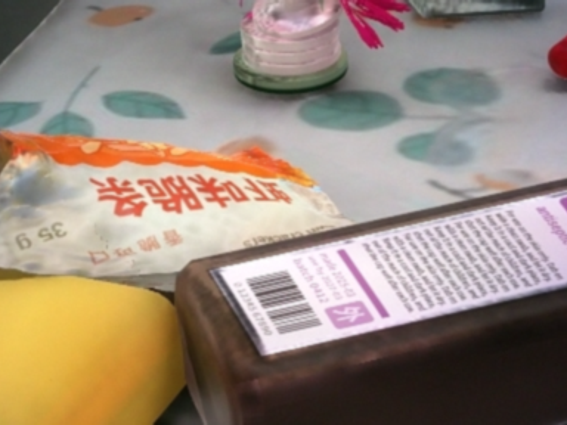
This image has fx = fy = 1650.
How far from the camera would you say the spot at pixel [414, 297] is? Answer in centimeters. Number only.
38.9
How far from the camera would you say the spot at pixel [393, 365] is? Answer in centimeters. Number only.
37.5
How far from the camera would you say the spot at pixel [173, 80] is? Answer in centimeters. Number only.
59.0
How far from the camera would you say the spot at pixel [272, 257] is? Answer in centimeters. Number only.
40.8
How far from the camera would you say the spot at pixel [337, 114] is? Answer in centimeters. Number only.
56.2
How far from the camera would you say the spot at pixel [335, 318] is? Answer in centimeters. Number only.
38.3
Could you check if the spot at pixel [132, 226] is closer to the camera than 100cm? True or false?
true
